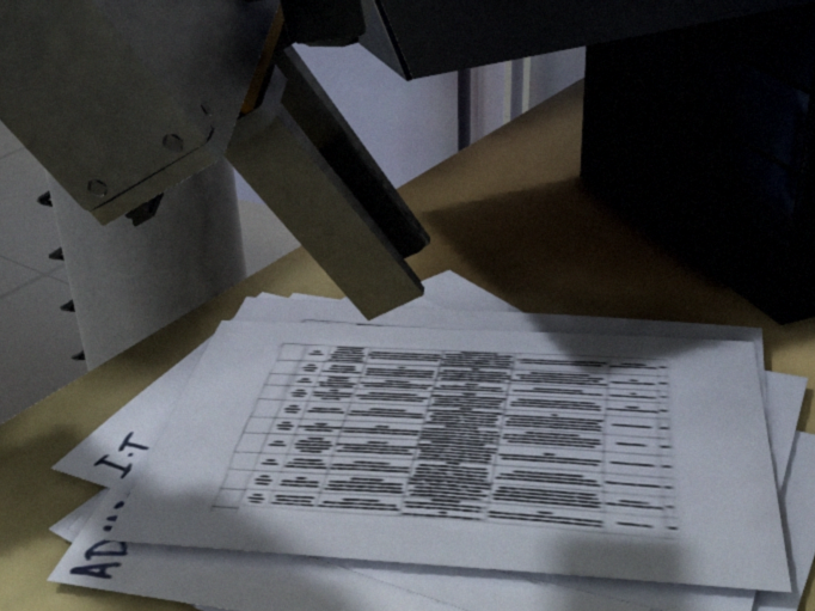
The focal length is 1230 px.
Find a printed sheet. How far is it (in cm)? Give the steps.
Position in the image: (280, 441)
Opposite edges: (167, 420), (772, 467)
Size in the image = √((772 − 167)² + (467 − 420)²) = 607 px
Real size ≈ 33.0 cm
Depth = focal length × real size ÷ size in the image = 1230 × 33.0 ÷ 607 = 66.9 cm
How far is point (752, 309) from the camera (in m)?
0.797
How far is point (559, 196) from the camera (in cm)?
95.7
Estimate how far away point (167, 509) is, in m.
0.637
